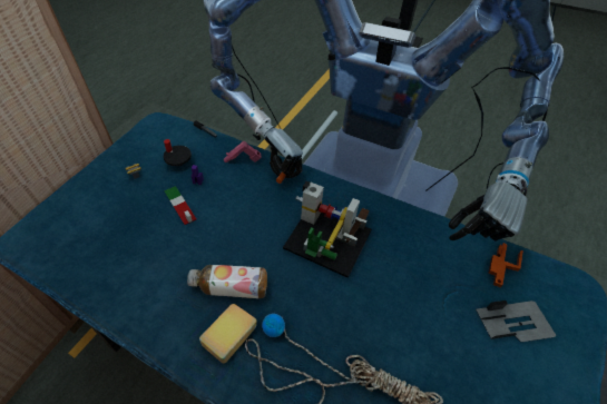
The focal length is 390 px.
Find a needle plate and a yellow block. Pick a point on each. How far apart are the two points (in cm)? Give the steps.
Needle plate: pixel (495, 326), depth ~ 85.8 cm
Yellow block: pixel (221, 337), depth ~ 83.1 cm
Offset in the image plane ~ 59.3 cm
Depth offset = 85.8 - 83.1 = 2.7 cm
Distance = sqrt(offset in the image plane**2 + depth offset**2) = sqrt(59.3**2 + 2.7**2) = 59.4 cm
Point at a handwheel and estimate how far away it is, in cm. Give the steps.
Location: (182, 151)
Opposite edges: (164, 152), (191, 154)
Span in pixels = sqrt((191 - 164)**2 + (154 - 152)**2) = 27 px
Actual span ~ 8.3 cm
Distance from the camera = focal length * actual span / span in pixels = 390 * 8.3 / 27 = 119.9 cm
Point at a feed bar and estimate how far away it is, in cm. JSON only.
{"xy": [498, 267], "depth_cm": 93.9}
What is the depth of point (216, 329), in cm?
84.2
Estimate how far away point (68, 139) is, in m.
1.26
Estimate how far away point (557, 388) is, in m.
0.78
